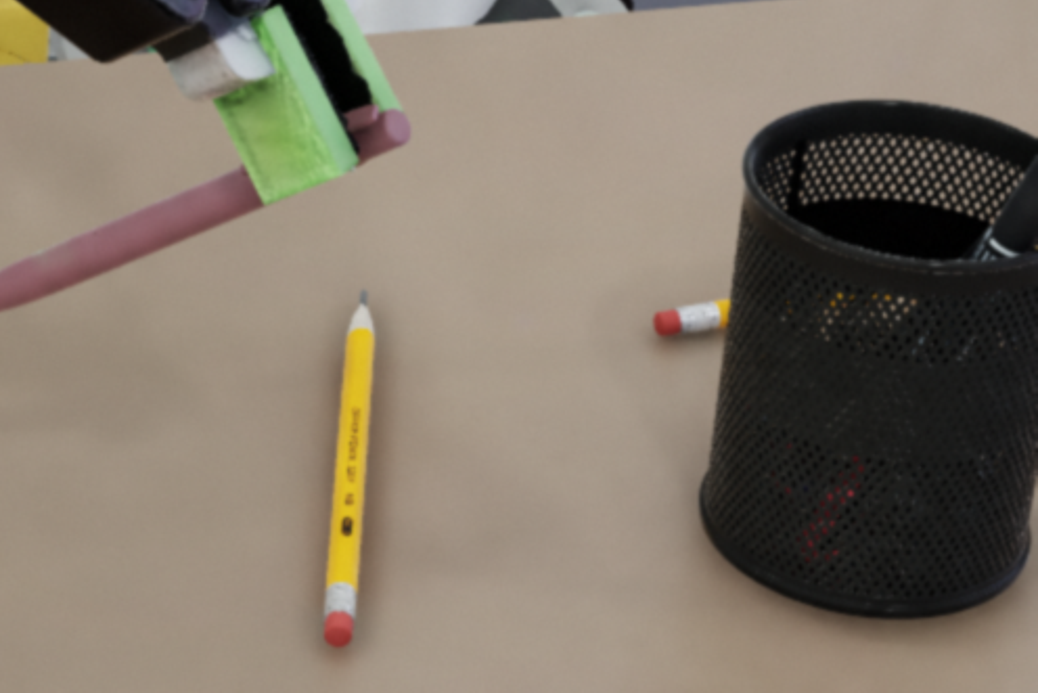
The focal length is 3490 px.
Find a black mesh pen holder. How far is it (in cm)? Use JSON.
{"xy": [903, 555], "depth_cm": 83.9}
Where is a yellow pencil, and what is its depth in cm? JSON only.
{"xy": [677, 323], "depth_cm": 95.6}
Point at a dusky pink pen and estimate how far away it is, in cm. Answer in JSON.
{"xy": [126, 248], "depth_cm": 76.6}
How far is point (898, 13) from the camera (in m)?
1.147
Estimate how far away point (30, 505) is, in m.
0.875
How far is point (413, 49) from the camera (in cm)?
110.9
